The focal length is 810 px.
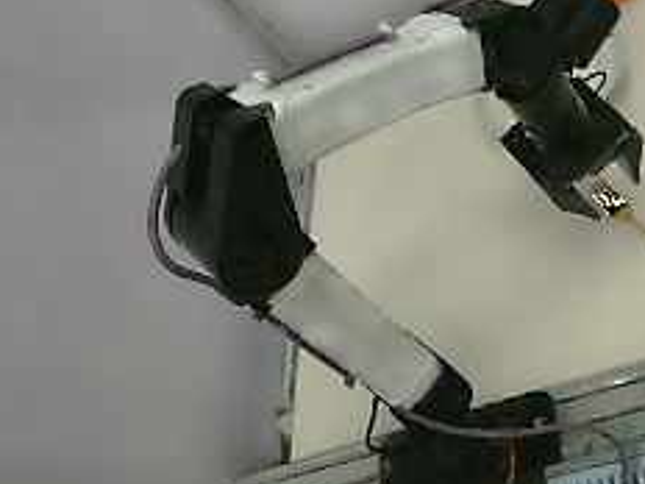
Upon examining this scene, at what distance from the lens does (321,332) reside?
62.3 cm

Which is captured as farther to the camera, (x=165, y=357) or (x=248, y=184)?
(x=165, y=357)

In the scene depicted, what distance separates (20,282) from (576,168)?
1.805 ft

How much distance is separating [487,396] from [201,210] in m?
0.414

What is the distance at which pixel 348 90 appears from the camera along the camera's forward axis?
1.818 ft

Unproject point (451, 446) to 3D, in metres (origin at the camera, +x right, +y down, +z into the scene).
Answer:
(0.121, 0.187, 0.730)

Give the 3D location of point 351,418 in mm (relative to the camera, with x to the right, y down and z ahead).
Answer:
(39, 201, 933)

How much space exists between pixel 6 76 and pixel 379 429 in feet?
1.795

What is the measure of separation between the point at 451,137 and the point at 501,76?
0.490 metres

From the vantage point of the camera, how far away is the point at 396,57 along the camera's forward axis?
1.853 feet

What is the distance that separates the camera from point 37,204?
35.74 inches

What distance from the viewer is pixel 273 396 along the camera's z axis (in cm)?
111.8

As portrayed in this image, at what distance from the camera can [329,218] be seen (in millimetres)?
1158

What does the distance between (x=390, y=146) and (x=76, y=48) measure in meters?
0.417

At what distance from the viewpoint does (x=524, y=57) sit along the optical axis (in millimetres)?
602

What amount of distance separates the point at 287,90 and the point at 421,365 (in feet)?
0.890

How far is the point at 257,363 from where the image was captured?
111.3 centimetres

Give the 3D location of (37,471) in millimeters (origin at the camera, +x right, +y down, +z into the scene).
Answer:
(-251, 209, 806)

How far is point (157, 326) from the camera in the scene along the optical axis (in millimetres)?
987
